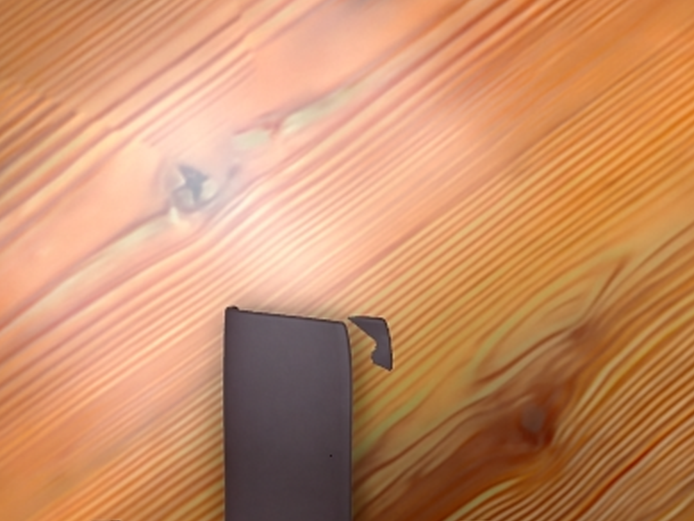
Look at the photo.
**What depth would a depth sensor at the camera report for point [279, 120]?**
around 202 millimetres

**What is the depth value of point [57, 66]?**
around 194 millimetres

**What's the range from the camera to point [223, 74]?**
around 200 millimetres

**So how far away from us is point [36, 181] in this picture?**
around 194 millimetres

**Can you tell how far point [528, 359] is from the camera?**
around 212 millimetres

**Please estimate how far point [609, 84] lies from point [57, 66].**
around 200 millimetres

